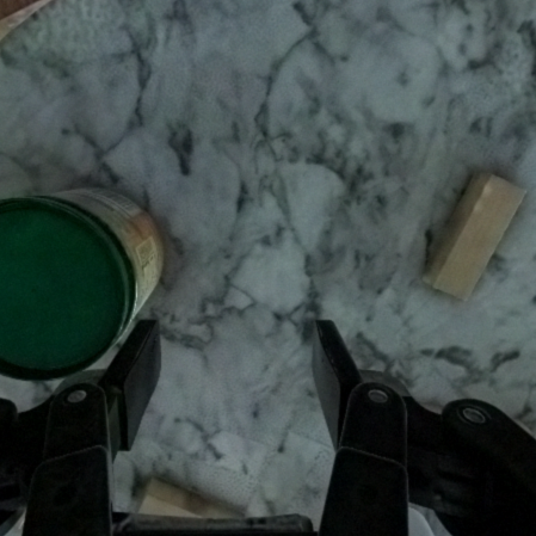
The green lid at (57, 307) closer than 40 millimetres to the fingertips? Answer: no
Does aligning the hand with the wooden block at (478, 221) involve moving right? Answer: yes
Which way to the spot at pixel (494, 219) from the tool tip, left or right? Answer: right
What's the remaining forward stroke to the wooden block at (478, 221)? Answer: ~0.087 metres
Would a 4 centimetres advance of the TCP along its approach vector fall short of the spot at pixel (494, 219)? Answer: yes
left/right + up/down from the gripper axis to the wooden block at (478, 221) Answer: right 0.141 metres / up 0.024 metres
